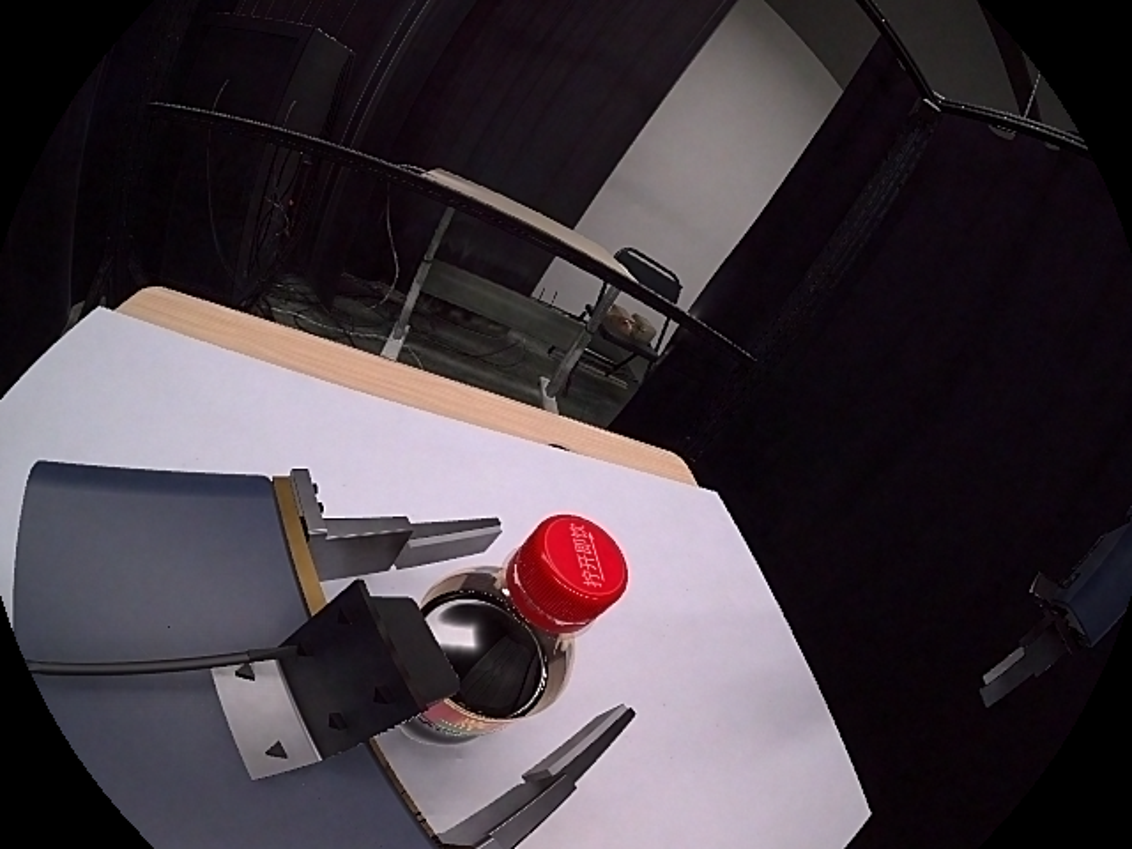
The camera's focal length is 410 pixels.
What's the minimum gripper opening that fits around the red plastic bottle cap at <575, 584>, in cm?
The width across the red plastic bottle cap at <575, 584> works out to 2.9 cm.
What depth does the camera see the red plastic bottle cap at <575, 584> at, in cm?
As far as I can tell, the red plastic bottle cap at <575, 584> is 9.4 cm from the camera.
